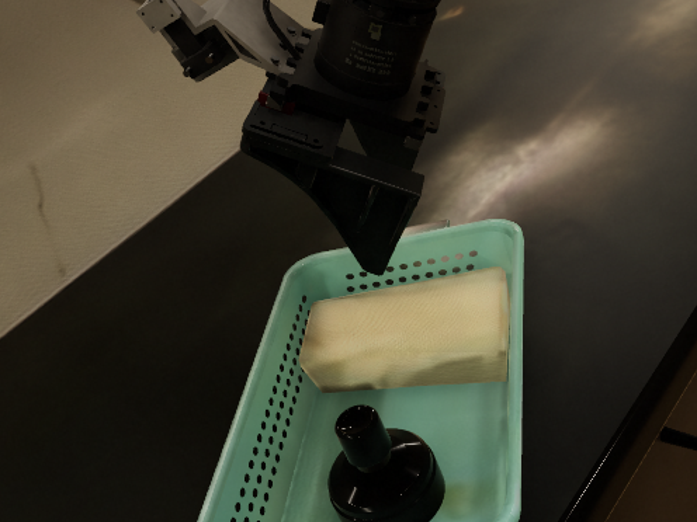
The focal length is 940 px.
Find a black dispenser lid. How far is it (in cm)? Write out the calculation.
Position in the image: (388, 473)
Edge pixels: (330, 469), (445, 483)
Size in the image = √((445 - 330)² + (483 - 469)²) = 116 px
Actual size ≈ 6.7 cm
Depth = focal length · actual size / size in the image = 940 · 6.7 / 116 = 54.3 cm
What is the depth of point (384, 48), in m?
0.497
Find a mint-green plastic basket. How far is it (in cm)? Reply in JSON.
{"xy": [485, 445], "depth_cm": 56.4}
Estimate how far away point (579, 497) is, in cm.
51.6
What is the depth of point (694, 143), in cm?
76.8
